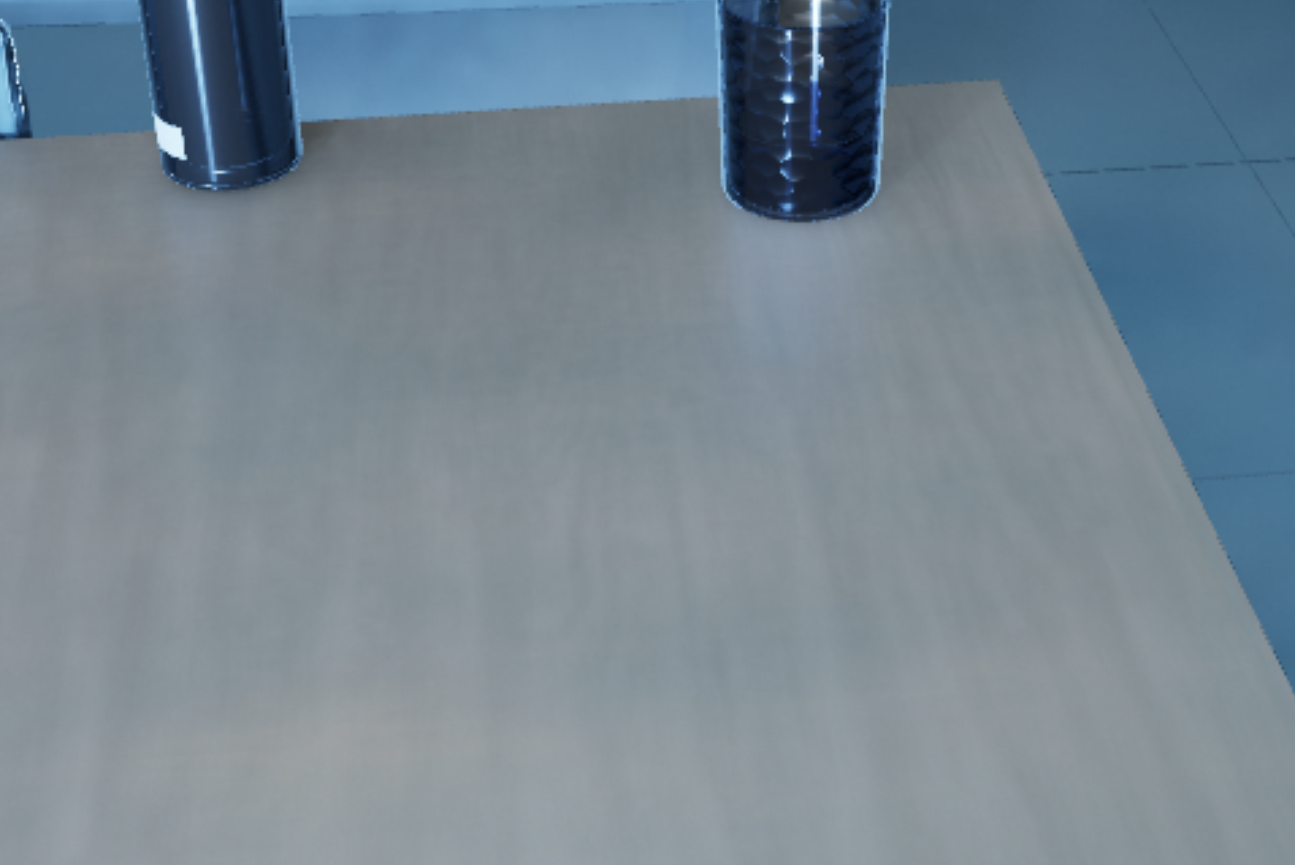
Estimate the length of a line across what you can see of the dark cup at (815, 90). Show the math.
True size ≈ 7.4 cm
Edge pixels: (717, 90), (883, 90)
Size in pixels = 883 - 717 = 166 px
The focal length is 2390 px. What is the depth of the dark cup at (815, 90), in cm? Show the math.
Distance from the camera = focal length × true size / size in pixels = 2390 × 7.4 / 166 = 106.5 cm
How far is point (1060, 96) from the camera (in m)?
2.88
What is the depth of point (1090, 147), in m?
2.77
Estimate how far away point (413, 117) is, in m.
1.18
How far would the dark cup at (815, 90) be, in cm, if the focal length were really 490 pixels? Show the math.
Distance from the camera = focal length × true size / size in pixels = 490 × 7.4 / 166 = 21.8 cm
